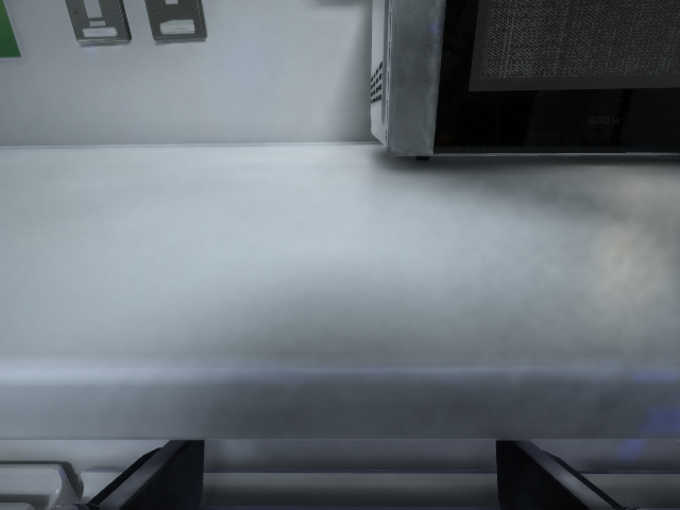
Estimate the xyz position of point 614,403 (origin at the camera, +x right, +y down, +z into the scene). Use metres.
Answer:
(0.060, 0.033, 0.075)

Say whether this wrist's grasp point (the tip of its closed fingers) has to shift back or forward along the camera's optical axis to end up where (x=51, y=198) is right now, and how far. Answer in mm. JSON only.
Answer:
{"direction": "forward", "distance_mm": 118}

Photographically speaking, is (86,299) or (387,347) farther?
(86,299)

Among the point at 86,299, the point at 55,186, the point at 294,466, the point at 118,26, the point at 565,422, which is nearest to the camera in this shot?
the point at 565,422

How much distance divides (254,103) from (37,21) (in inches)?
13.84

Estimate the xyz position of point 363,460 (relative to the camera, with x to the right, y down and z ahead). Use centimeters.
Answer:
(0.9, 7.4, 12.3)

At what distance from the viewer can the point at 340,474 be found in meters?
0.12

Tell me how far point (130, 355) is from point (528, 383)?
88mm

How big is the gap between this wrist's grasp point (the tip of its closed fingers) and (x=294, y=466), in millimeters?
26

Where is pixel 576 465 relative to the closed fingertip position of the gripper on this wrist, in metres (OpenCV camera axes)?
(0.082, 0.012, 0.009)

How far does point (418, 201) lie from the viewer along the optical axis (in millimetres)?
210

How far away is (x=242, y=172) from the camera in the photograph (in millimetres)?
325

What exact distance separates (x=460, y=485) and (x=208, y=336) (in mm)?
103

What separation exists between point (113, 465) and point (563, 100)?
0.38m

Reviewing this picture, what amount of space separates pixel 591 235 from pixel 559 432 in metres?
0.10

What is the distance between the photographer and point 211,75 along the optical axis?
0.57 m

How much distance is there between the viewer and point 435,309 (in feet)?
0.31

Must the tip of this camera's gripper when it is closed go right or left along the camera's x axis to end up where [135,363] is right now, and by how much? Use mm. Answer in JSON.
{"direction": "left", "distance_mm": 48}

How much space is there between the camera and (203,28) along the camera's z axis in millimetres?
536

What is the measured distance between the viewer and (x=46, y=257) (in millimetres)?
133

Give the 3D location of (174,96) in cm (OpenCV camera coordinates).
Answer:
(-27.8, -26.8, 57.9)

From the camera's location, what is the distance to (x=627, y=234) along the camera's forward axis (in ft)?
0.49

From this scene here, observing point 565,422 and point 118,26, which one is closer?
point 565,422

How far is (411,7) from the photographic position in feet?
0.90

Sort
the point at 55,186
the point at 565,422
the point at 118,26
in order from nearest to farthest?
the point at 565,422 → the point at 55,186 → the point at 118,26

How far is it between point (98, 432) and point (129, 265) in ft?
0.20

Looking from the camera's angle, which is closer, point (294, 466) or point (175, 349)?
point (175, 349)
